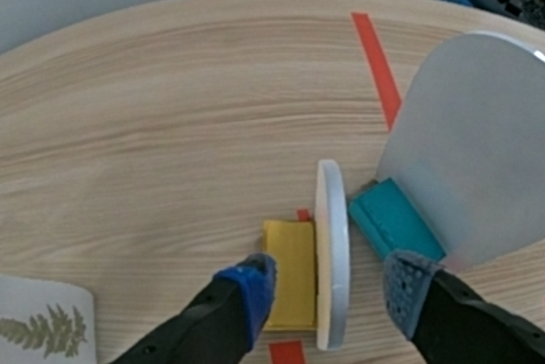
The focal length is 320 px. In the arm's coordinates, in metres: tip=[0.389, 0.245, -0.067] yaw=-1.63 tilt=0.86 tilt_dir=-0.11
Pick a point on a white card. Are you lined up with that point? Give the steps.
White card: pixel (314, 291)
Going straight down, the gripper lands at: (325, 263)
Offset right in the picture ~ -0.001 m
Offset up in the picture ~ -0.005 m
Picture right, in the arm's axes = (cos(yaw), sin(yaw)) = (cos(-1.63), sin(-1.63)) = (-0.059, -0.998)
Picture up, in the arm's axes = (-sin(yaw), cos(yaw)) = (0.998, -0.059)
Move = offset right * picture right + offset up * picture up = -0.001 * (-0.059, -0.998) + (-0.005) * (0.998, -0.059) = (-0.005, 0.001) m
Target = tip + move = (0.389, 0.245) + (-0.005, 0.001) = (0.384, 0.246) m
Distance to move = sqrt((-0.005)**2 + 0.001**2) = 0.005 m
Lined up (within 0.02 m)? 0.005 < 0.02, so yes
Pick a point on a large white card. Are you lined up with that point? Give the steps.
Large white card: pixel (506, 131)
Going straight down, the gripper lands at: (325, 263)
Offset right in the picture ~ 0.069 m
Offset up in the picture ~ 0.040 m
Picture right, in the arm's axes = (cos(yaw), sin(yaw)) = (cos(-1.63), sin(-1.63)) = (-0.059, -0.998)
Picture up, in the arm's axes = (-sin(yaw), cos(yaw)) = (0.998, -0.059)
Move = offset right * picture right + offset up * picture up = 0.069 * (-0.059, -0.998) + 0.040 * (0.998, -0.059) = (0.036, -0.071) m
Target = tip + move = (0.389, 0.245) + (0.036, -0.071) = (0.425, 0.174) m
Distance to move = sqrt(0.036**2 + (-0.071)**2) = 0.080 m
Lined up (within 0.02 m)? 0.080 >= 0.02, so no
